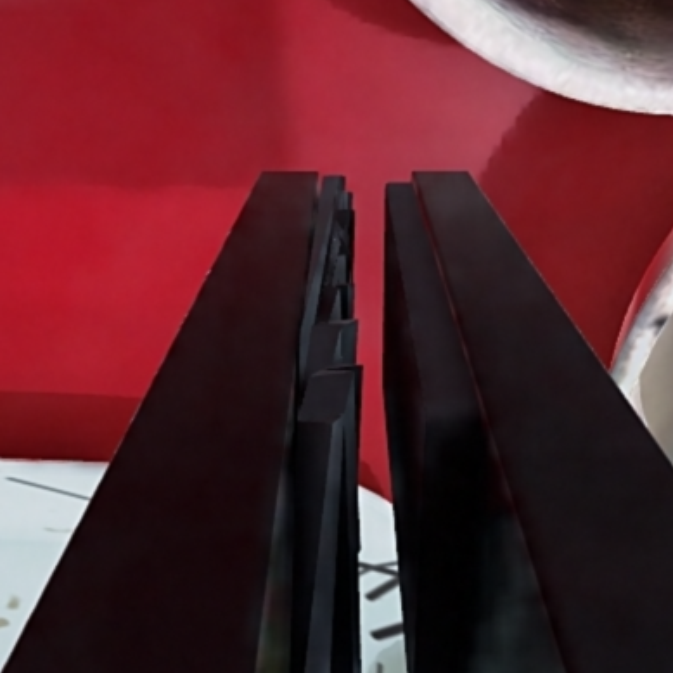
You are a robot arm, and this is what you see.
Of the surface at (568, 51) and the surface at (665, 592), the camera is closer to the surface at (665, 592).
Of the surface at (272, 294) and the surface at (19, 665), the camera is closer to the surface at (19, 665).
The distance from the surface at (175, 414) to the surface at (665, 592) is 2.4 centimetres.
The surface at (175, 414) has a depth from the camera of 3.6 centimetres.
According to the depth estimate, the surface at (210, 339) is 4.3 centimetres from the camera.
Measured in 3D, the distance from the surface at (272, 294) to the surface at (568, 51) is 7.2 centimetres.
